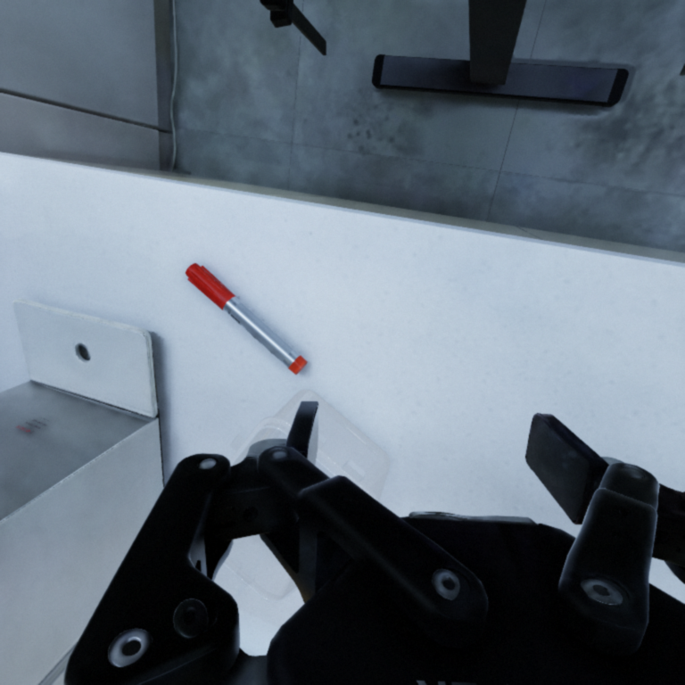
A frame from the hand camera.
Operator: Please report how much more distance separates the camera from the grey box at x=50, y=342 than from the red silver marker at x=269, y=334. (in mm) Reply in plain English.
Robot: The grey box at x=50, y=342 is farther by 79 millimeters.
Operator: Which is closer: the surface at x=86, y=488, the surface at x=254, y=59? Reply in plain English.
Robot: I'd say the surface at x=86, y=488.
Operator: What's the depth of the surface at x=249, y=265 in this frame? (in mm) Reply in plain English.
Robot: It's about 347 millimeters away.
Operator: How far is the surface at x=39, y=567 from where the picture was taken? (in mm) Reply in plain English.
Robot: 322 millimeters from the camera.
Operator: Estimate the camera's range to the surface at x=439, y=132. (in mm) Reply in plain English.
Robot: Looks like 1013 millimeters.
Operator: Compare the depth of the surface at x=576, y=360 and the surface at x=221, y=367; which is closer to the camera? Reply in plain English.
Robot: The nearer one is the surface at x=576, y=360.
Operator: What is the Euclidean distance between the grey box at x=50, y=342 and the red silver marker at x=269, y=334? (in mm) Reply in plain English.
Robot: approx 269 millimeters
